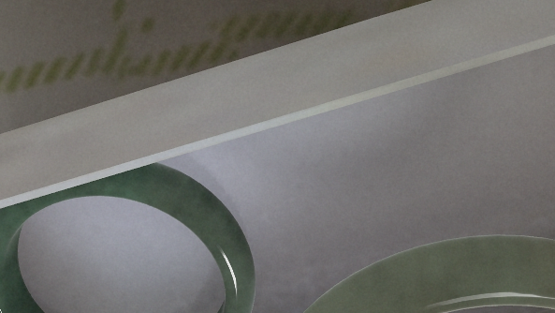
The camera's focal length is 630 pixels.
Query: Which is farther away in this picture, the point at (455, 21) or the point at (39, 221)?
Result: point at (39, 221)
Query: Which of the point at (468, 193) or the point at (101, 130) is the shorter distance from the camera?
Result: point at (101, 130)
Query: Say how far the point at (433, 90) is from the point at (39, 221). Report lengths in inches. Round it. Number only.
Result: 4
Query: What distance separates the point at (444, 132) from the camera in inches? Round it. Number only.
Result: 6
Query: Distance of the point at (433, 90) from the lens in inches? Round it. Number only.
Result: 6
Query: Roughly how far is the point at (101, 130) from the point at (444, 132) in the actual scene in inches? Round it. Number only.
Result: 3
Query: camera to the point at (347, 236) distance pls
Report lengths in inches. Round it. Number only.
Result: 7
